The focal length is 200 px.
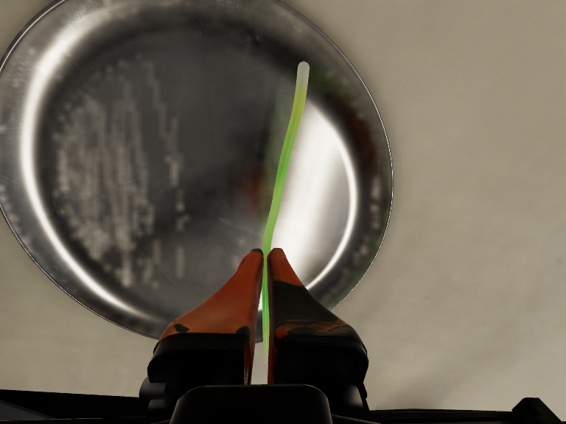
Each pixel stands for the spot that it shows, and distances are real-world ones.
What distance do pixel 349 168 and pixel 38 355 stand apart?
13.93 inches

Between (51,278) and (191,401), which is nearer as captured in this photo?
(191,401)

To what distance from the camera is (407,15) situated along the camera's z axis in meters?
0.114

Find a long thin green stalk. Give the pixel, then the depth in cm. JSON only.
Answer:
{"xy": [303, 82], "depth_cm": 8.1}

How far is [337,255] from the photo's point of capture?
0.174 metres

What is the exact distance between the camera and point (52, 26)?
3.78 inches

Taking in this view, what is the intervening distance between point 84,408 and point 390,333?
0.435 metres

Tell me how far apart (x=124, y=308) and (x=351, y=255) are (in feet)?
0.677

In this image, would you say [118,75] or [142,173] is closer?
[118,75]

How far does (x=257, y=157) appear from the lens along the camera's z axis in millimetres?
138

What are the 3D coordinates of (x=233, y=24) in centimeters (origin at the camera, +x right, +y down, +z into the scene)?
(-2.7, -10.2, 10.6)

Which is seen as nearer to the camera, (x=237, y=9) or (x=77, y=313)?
(x=237, y=9)

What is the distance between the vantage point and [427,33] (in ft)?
0.386

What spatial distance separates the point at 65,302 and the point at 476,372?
490 mm

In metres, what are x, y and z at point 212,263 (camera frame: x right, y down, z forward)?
(-0.061, 0.045, 0.169)

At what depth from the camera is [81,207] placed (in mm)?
143

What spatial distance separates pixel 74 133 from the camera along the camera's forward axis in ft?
0.408

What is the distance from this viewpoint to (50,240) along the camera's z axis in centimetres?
14.5
